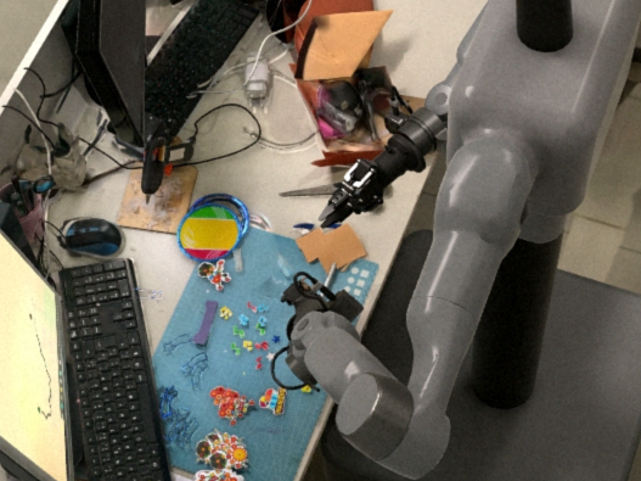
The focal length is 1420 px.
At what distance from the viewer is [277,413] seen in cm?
229.3

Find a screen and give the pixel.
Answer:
(37, 408)

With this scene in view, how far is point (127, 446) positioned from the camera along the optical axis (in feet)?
7.404

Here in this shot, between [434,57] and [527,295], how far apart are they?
518 mm

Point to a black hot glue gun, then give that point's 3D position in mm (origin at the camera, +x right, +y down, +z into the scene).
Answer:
[157,156], at (-285, -147, 2470)

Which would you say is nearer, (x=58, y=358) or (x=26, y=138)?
(x=58, y=358)

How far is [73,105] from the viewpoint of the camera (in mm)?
2623

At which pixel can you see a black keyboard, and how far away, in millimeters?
(100,336), 2362 millimeters

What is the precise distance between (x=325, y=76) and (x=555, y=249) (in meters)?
0.543

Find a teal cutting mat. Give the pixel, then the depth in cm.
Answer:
(286, 445), 227.0 cm

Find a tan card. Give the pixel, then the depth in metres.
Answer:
(324, 51), 2.543 metres

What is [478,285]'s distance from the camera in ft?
5.674

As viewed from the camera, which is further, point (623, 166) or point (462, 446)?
point (623, 166)

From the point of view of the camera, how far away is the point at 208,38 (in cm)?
264.7

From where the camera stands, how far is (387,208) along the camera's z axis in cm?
247.7

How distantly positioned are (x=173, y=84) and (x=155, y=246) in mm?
326

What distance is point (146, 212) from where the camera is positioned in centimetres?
249.2

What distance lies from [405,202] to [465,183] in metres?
0.721

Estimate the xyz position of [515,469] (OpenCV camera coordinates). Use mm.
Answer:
(375, 441, 2738)

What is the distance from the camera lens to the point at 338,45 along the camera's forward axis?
255.9 centimetres

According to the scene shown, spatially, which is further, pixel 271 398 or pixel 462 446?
pixel 462 446

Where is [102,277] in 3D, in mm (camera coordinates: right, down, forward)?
(-372, 62, 2418)
